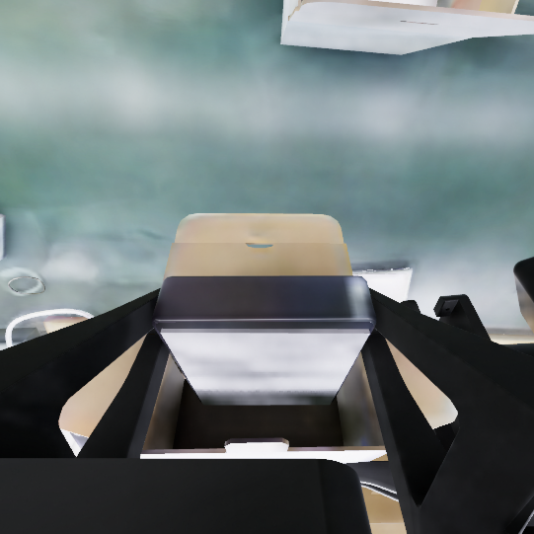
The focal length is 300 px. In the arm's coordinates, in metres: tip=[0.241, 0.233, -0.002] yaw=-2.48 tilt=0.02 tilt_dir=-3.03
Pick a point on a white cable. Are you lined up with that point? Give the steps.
White cable: pixel (15, 322)
Going straight down, the gripper lands at: (266, 219)
Error right in the image ≈ -0.253 m
Error up in the image ≈ -0.133 m
Image right, in the arm's axes = (cos(yaw), sin(yaw)) = (cos(-2.48), sin(-2.48)) = (-0.789, -0.614)
Image up, in the arm's axes = (-sin(yaw), cos(yaw)) = (0.614, -0.789)
Move = error right × image right + error up × image up = -0.253 × (-0.789, -0.614) + (-0.133) × (0.614, -0.789) = (0.118, 0.260) m
Target = tip + move = (0.241, 0.233) + (0.118, 0.260) = (0.359, 0.493) m
Distance to move = √(0.118² + 0.260²) = 0.286 m
Lined up (within 0.02 m)? 0.286 ≥ 0.02, so no
